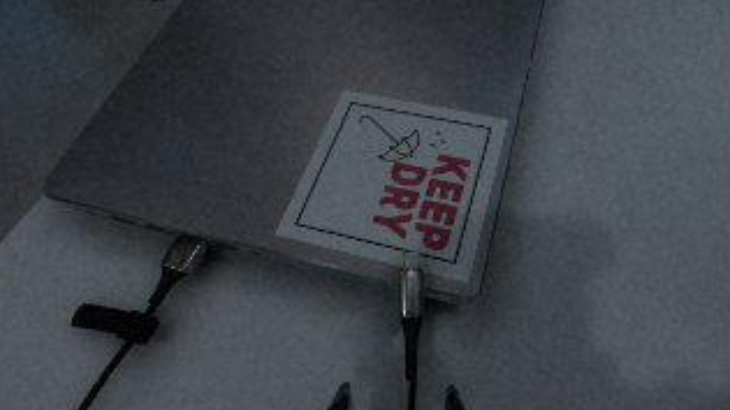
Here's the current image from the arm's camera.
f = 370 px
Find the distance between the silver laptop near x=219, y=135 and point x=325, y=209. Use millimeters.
77

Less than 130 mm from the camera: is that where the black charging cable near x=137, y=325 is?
nope

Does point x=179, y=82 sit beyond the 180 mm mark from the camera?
yep

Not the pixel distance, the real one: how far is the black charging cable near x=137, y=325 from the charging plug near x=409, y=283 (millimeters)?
123

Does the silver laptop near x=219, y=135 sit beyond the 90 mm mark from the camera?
yep

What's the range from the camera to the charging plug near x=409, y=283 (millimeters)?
145

